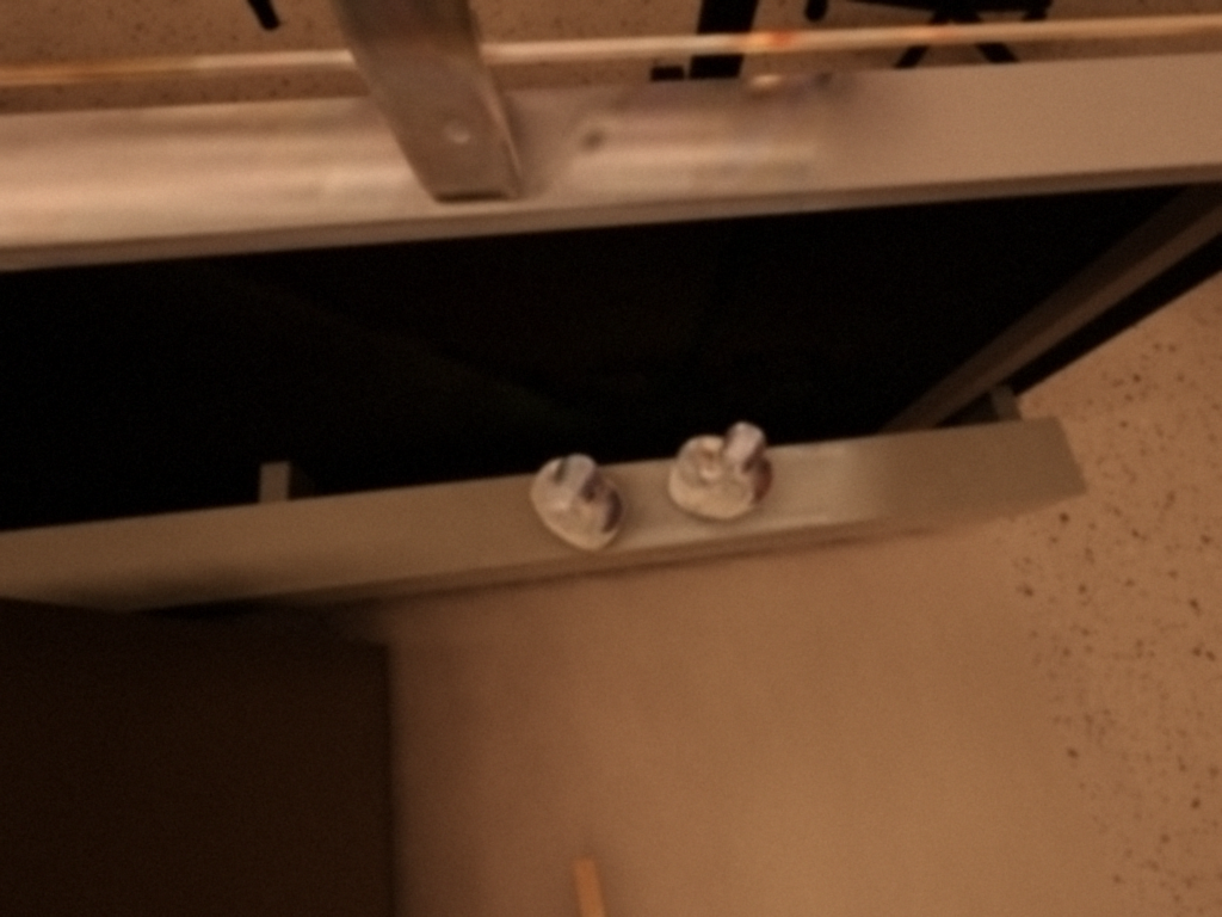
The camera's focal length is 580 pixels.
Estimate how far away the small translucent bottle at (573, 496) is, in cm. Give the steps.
Real size ≈ 9.0 cm
Edges: (543, 466), (612, 535)
Size in pixels = √((612 − 543)² + (535 − 466)²) = 98 px
Distance from the camera = focal length × real size ÷ size in pixels = 580 × 9.0 ÷ 98 = 53.3 cm
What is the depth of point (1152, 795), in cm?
96.3
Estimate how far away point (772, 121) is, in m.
0.313
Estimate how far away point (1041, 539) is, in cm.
110.2
